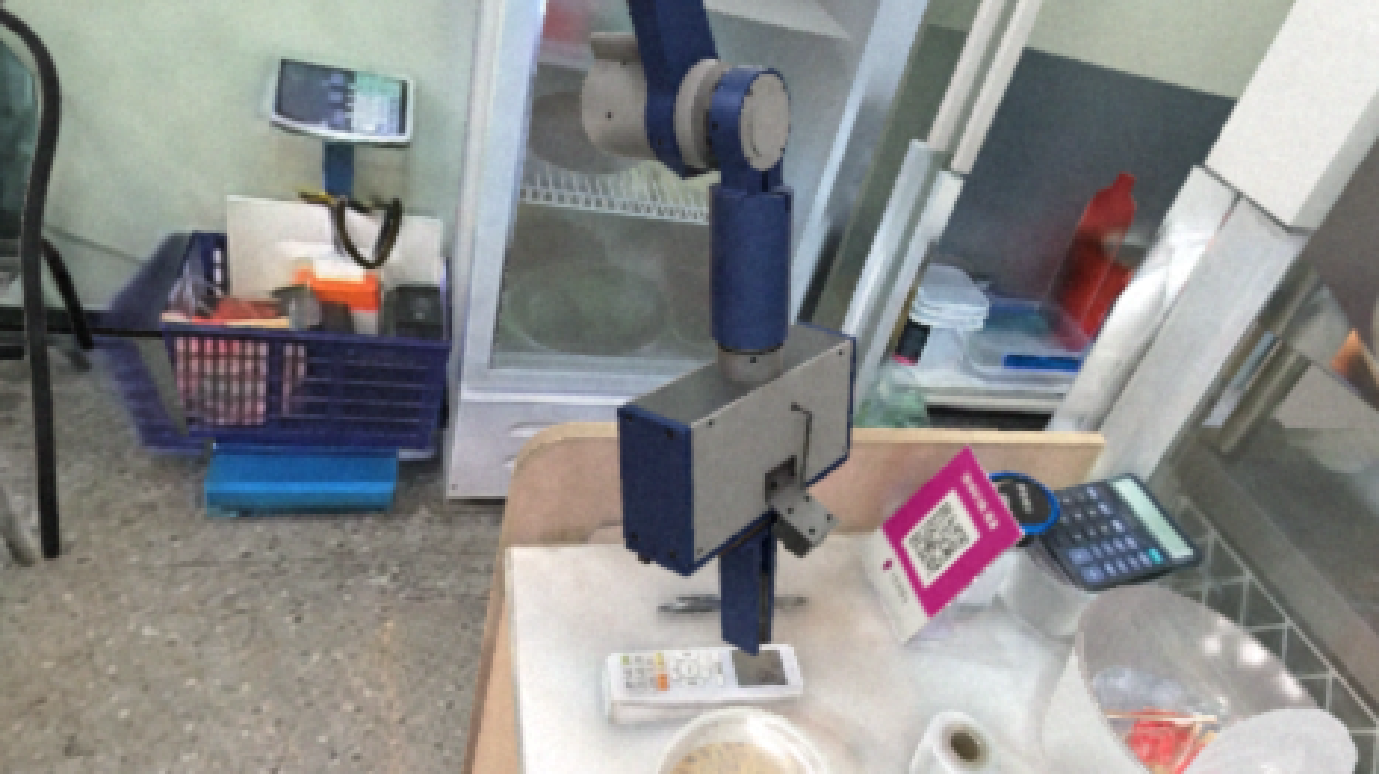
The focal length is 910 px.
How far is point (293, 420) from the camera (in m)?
1.668
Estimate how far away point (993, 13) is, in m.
1.267
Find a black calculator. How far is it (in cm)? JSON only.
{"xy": [1108, 512], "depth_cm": 90.0}
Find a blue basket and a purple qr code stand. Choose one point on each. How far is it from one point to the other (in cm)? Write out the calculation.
Blue basket: pixel (385, 406), depth ≈ 169.7 cm
Purple qr code stand: pixel (970, 530), depth ≈ 82.2 cm
Gap across the image ≈ 95.5 cm
Depth gap = 169.7 - 82.2 = 87.5 cm
Straight-line distance = √(gap across the image² + depth gap²) = √(95.5² + 87.5²) = 129.5 cm
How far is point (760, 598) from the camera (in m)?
0.539
